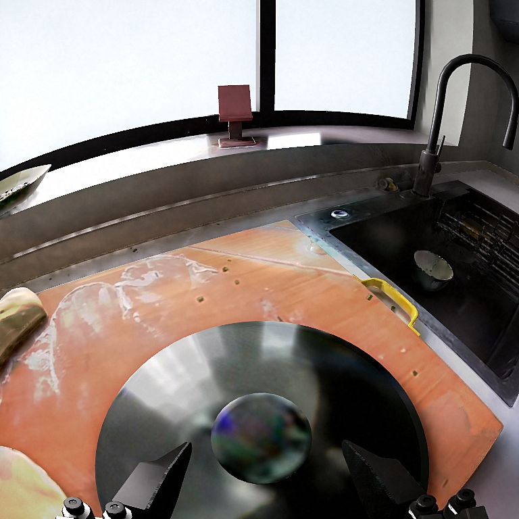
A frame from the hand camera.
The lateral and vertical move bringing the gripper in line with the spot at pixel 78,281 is 244 mm left and 86 mm up.
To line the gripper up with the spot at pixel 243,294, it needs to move 21 mm left.
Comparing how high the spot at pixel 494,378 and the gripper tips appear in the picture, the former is higher.
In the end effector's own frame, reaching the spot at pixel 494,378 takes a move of 260 mm right, 30 mm down and 89 mm forward.
